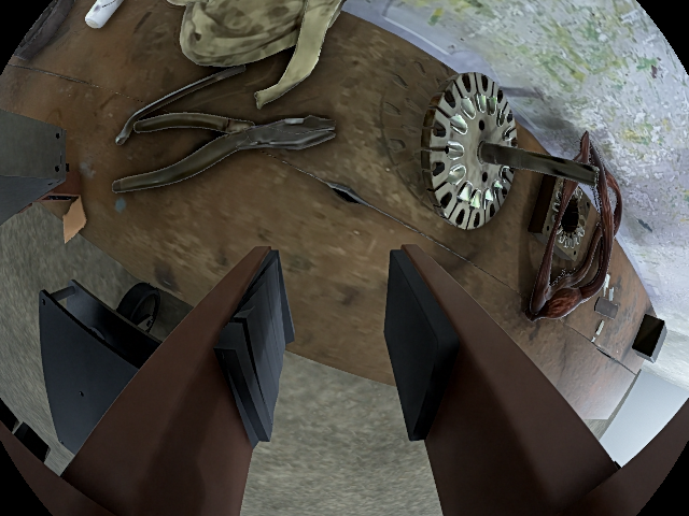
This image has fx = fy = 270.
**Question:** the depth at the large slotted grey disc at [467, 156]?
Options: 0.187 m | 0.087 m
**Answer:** 0.187 m

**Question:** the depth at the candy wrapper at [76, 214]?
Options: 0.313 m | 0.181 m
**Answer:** 0.181 m

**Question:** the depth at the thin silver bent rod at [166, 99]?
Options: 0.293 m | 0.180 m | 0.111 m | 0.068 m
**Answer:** 0.180 m

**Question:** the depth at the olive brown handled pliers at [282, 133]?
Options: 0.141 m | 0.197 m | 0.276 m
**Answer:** 0.197 m

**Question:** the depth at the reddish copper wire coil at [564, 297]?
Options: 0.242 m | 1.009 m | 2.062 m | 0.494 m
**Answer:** 0.242 m

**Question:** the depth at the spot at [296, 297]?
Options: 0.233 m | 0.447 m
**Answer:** 0.233 m

